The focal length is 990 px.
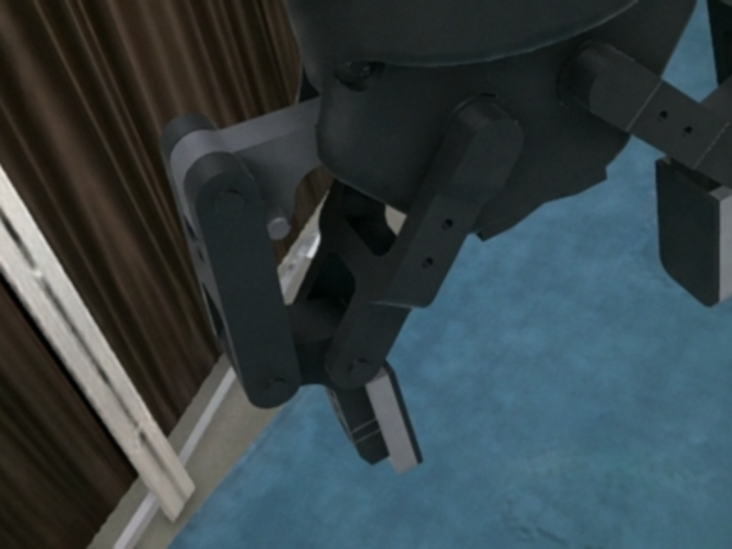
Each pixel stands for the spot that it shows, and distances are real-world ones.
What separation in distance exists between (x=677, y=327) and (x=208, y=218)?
1.456 ft

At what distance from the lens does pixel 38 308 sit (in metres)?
0.961

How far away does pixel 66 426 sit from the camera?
1.073 meters

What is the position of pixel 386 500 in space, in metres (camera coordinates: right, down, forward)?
(0.011, 0.120, 0.525)

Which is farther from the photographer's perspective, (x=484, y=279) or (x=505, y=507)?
(x=484, y=279)

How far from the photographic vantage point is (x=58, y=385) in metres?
1.038

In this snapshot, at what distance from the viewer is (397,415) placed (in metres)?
0.228

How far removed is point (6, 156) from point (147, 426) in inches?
17.47

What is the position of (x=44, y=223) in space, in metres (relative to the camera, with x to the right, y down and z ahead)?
(-0.311, -0.049, 0.948)

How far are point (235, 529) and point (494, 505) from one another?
0.453 feet

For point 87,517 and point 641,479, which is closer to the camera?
point 641,479

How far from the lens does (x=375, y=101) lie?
0.177 meters

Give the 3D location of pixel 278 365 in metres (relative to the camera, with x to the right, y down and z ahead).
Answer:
(-0.018, 0.019, 0.202)

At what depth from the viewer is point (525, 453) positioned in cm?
53.2

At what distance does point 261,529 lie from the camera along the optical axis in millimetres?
525

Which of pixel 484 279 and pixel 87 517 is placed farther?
pixel 87 517

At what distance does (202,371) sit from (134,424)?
154 mm

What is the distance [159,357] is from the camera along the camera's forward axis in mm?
1206

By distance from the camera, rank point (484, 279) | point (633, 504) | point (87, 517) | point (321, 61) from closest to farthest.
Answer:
1. point (321, 61)
2. point (633, 504)
3. point (484, 279)
4. point (87, 517)

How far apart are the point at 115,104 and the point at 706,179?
0.848 m

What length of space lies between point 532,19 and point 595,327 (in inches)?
17.38

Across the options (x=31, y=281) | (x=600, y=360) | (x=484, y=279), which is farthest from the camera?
(x=31, y=281)

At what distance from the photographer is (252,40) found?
1.209 m
